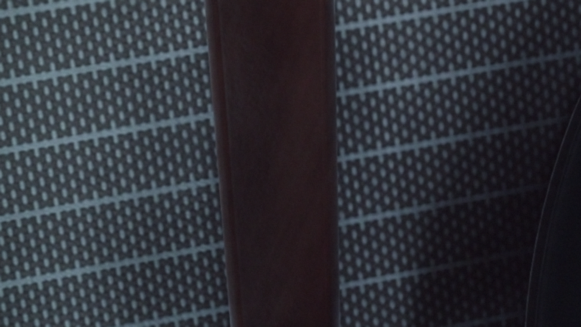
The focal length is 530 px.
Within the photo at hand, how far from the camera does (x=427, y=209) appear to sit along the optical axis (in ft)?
0.352

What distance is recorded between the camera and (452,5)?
0.106 metres

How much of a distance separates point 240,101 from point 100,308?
0.062 metres

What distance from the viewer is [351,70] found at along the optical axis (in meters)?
0.105

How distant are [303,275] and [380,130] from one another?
0.156 feet

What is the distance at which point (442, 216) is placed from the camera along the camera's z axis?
10.7cm

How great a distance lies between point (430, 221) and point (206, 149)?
47 mm

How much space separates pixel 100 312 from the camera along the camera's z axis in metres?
0.103

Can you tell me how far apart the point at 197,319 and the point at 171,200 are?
0.079ft

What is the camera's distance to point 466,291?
108 mm

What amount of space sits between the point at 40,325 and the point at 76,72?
0.162 feet

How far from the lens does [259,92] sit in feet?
0.207

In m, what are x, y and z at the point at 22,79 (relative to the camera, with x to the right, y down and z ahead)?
(-0.051, -0.016, 0.101)

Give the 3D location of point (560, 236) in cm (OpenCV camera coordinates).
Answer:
(4.2, 1.1, 8.3)

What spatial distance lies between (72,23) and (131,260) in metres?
0.047

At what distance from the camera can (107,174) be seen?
0.336 ft

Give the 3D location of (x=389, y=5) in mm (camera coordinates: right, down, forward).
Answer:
(20, -31, 105)

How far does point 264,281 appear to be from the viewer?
66 millimetres
